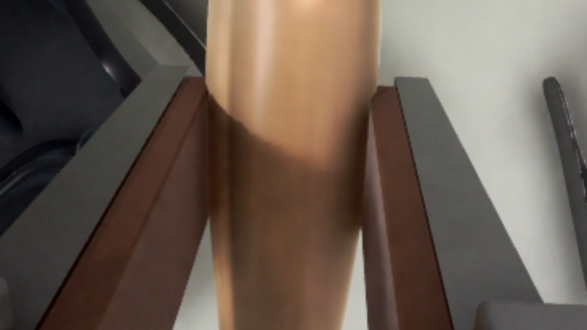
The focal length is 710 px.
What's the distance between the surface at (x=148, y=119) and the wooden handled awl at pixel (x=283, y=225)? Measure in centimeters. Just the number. 1.8
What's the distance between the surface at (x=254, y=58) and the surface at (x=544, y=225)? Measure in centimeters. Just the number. 14.1
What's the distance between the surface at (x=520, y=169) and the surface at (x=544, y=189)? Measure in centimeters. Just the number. 0.9
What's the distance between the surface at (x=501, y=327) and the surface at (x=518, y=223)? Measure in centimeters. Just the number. 16.3
